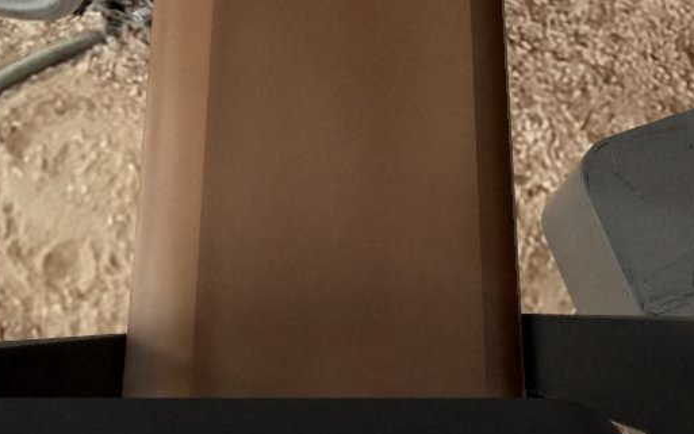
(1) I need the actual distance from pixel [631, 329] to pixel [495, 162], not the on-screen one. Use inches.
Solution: My estimate is 1.7in.
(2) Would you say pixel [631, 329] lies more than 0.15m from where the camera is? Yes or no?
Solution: No
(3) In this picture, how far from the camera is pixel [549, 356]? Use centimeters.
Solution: Estimated at 10.5cm.
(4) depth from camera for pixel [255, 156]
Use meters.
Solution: That's 0.116m.
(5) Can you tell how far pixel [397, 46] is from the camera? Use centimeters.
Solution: I'd say 12.0cm.
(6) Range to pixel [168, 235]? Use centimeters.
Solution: 11.8cm from the camera.
